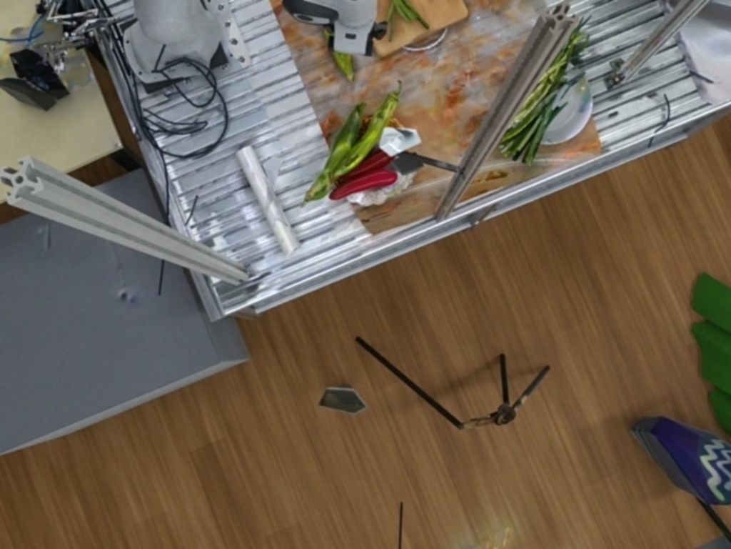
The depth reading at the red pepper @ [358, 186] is 205 cm.
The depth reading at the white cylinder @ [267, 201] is 207 cm.
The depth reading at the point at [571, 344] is 284 cm.
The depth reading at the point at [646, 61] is 200 cm.
